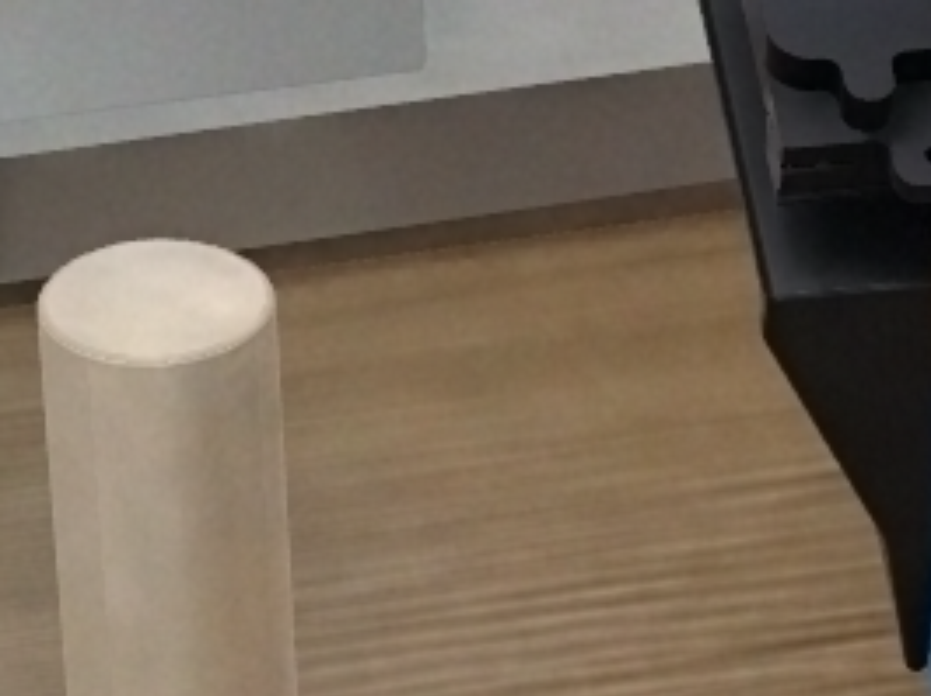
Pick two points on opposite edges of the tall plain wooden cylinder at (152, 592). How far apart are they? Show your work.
Physical span ≈ 2.9 cm
Edges: (60, 599), (289, 583)
Span in pixels = √((289 − 60)² + (599 − 583)²) = 230 px
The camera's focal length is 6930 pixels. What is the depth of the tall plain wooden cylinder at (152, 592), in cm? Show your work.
Distance from the camera = focal length × physical span / span in pixels = 6930 × 2.9 / 230 = 87.4 cm
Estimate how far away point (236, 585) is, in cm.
86.9
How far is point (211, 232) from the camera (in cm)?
104.3
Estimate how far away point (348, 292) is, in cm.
103.1
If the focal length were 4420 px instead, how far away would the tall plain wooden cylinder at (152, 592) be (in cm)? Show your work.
Distance from the camera = focal length × physical span / span in pixels = 4420 × 2.9 / 230 = 55.7 cm
